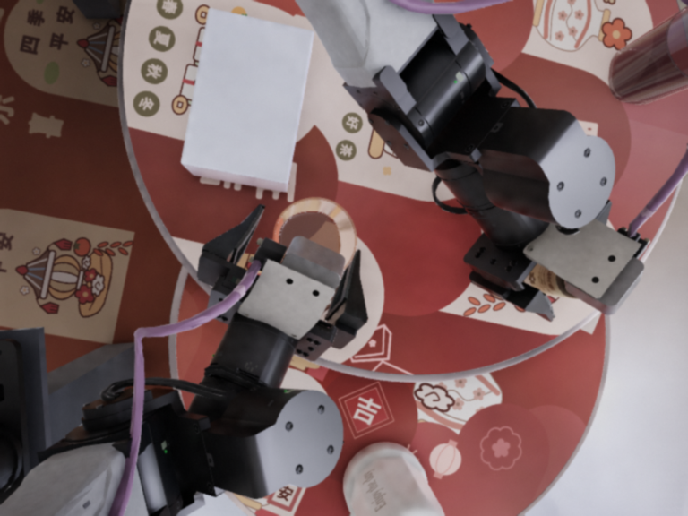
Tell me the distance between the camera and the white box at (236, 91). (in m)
Around 0.447 m
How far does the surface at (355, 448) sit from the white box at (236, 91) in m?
Around 0.388 m
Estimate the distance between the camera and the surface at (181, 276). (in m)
Around 0.550 m
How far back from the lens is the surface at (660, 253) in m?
Around 1.009 m
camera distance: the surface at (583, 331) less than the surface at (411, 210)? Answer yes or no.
No
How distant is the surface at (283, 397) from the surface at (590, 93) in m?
Around 0.456 m
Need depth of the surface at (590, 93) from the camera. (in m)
Around 0.551 m
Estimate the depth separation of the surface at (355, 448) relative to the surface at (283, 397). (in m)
Around 0.258 m
